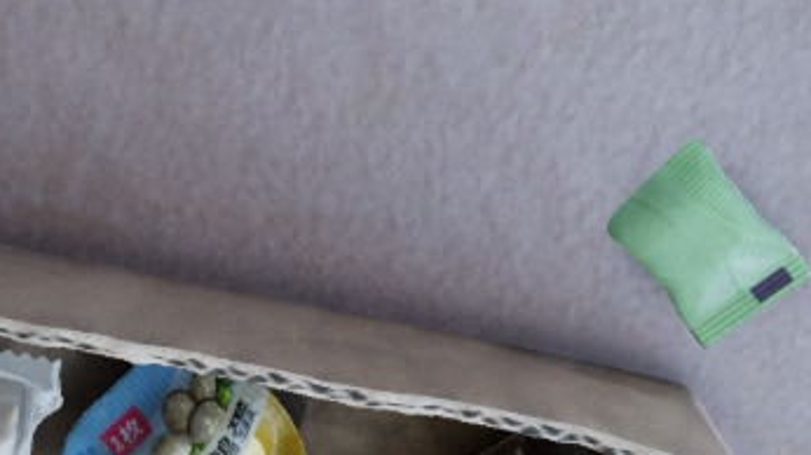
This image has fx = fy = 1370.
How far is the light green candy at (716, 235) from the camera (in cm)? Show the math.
True size ≈ 2.4 cm
Endpoints: (660, 283), (752, 207)
Apparent size = √((752 - 660)² + (283 - 207)²) = 119 px
Depth = focal length × true size / apparent size = 1370 × 2.4 / 119 = 27.6 cm
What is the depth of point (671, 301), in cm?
28.8
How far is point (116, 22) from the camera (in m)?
0.262
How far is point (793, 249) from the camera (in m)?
0.285
